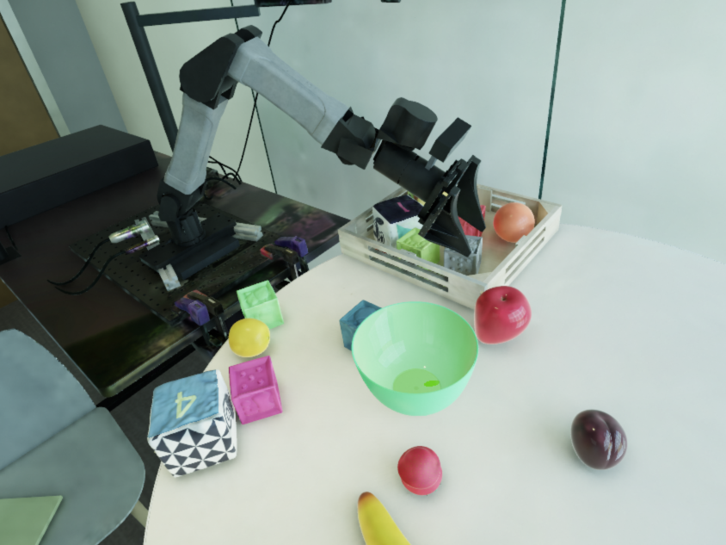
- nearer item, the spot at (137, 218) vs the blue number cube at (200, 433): The blue number cube at (200, 433)
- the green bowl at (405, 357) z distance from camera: 64.7cm
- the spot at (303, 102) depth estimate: 69.0cm
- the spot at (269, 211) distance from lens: 113.8cm
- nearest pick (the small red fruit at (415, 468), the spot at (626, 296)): The small red fruit at (415, 468)
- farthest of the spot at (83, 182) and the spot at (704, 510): The spot at (83, 182)
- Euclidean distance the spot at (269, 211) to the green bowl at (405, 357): 63.2cm
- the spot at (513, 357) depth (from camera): 64.3cm
